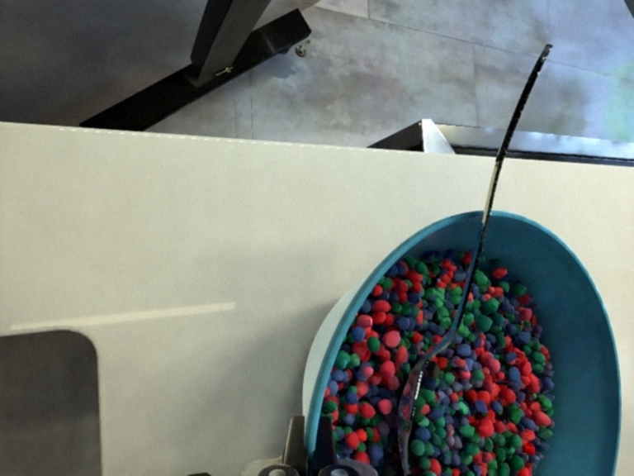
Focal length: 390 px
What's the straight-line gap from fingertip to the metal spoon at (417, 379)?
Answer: ~4.9cm.
